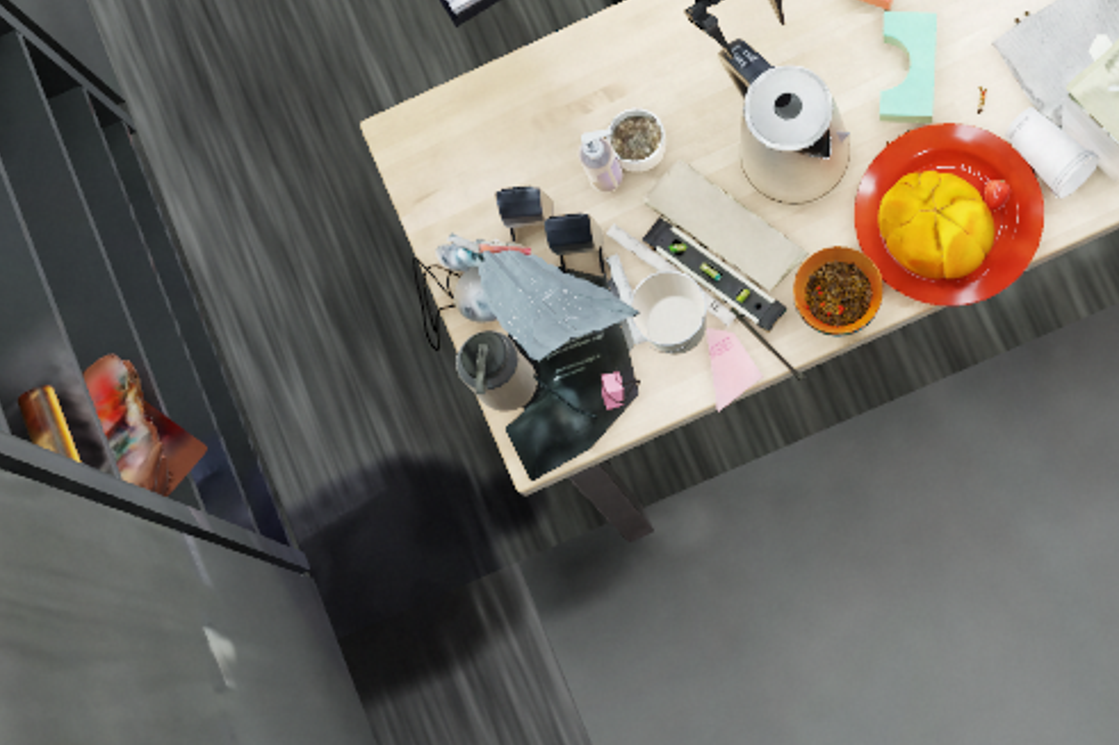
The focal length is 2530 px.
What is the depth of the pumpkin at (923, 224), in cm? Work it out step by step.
True size ≈ 15.2 cm
Opposite edges: (880, 224), (993, 224)
Size in the image = 993 − 880 = 113 px
Distance from the camera = focal length × true size ÷ size in the image = 2530 × 15.2 ÷ 113 = 340.3 cm
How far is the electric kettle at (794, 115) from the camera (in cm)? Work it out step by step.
True size ≈ 12.9 cm
Opposite edges: (740, 127), (836, 107)
Size in the image = √((836 − 740)² + (127 − 107)²) = 98 px
Distance from the camera = focal length × true size ÷ size in the image = 2530 × 12.9 ÷ 98 = 333.0 cm
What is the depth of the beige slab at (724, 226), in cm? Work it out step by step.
True size ≈ 22.4 cm
Opposite edges: (661, 180), (788, 274)
Size in the image = √((788 − 661)² + (274 − 180)²) = 158 px
Distance from the camera = focal length × true size ÷ size in the image = 2530 × 22.4 ÷ 158 = 358.7 cm
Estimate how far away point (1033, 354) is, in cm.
444.4
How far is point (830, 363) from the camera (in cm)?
448.9
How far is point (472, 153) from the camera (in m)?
3.623
